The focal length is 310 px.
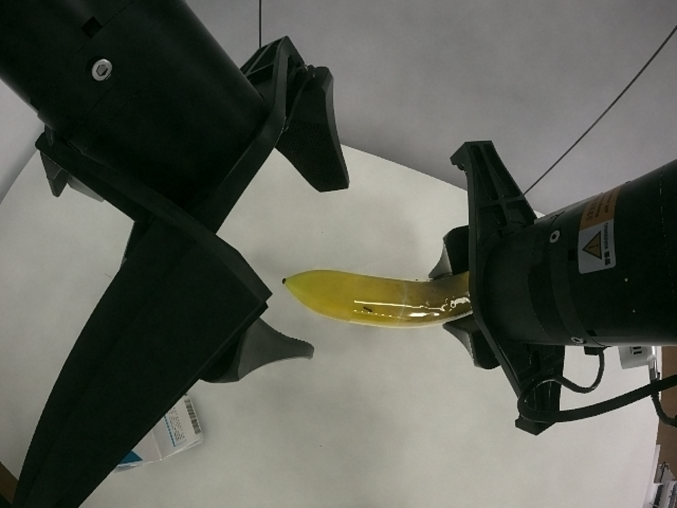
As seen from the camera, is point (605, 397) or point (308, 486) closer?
point (308, 486)

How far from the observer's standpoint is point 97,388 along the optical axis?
0.060m

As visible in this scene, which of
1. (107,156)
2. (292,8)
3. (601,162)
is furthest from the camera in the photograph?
(601,162)

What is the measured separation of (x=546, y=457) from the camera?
0.867 ft

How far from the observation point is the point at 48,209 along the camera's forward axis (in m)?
0.294

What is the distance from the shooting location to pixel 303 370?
278mm

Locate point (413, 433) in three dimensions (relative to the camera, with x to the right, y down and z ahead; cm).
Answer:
(7.3, 17.7, 26.7)

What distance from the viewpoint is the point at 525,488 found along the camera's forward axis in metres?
0.247

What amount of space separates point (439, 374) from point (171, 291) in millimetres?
294

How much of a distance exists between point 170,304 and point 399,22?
0.314 metres

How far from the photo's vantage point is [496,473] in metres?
0.254

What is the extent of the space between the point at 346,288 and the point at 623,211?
0.531 feet

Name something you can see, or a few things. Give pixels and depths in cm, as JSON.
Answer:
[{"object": "yellow banana", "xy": [416, 298], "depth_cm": 20.1}]

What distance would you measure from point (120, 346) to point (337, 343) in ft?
0.808

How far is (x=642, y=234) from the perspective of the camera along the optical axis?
0.178 ft

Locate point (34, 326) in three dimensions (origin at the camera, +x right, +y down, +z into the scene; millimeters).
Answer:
(-358, 85, 236)

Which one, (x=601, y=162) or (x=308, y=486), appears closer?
(x=308, y=486)

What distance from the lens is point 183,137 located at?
0.071m
